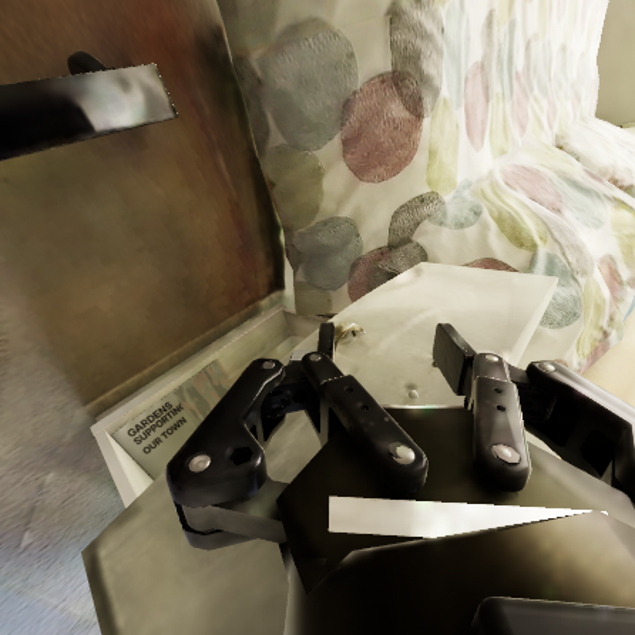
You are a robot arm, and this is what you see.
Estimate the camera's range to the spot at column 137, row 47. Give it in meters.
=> 0.547 m.
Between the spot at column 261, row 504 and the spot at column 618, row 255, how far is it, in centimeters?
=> 91.6 cm.
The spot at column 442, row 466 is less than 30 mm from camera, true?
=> Nope.
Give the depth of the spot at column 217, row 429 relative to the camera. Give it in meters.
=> 0.083 m.
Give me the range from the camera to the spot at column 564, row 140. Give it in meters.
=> 0.942 m.
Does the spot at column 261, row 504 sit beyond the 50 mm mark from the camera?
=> Yep.
